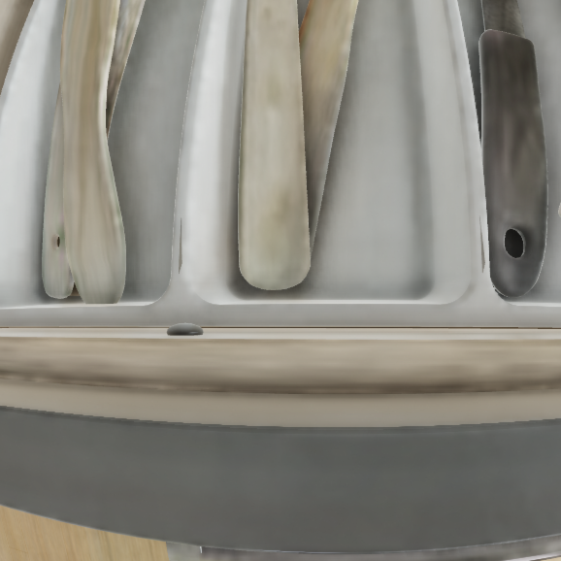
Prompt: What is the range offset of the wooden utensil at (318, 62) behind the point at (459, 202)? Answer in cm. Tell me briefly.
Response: About 2.5 cm further away.

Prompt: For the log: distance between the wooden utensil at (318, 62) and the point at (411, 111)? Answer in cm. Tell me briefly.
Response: I get 4.5 cm.

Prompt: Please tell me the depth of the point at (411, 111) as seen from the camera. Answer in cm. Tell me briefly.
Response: Looks like 16.5 cm.

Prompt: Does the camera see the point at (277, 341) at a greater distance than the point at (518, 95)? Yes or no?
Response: no

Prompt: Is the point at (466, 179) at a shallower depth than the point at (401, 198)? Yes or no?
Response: yes

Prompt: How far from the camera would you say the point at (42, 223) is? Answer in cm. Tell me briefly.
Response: 17.9 cm from the camera.

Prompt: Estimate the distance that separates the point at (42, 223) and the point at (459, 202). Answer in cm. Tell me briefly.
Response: 17.9 cm

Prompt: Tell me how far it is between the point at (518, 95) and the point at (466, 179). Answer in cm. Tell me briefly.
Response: Straight line: 6.5 cm.

